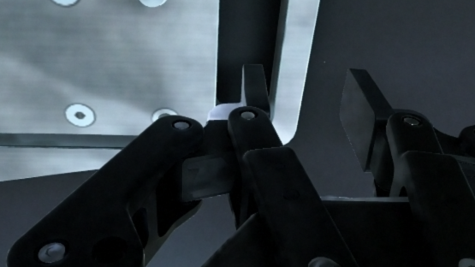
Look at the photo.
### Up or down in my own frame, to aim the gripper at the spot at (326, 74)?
Down

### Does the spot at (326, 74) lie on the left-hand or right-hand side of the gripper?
Right

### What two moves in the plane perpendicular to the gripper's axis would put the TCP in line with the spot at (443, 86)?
9.4 cm to the right, 3.5 cm down

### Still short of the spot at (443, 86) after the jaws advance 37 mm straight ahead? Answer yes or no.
Yes

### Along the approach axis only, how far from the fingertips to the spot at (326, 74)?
7.0 cm

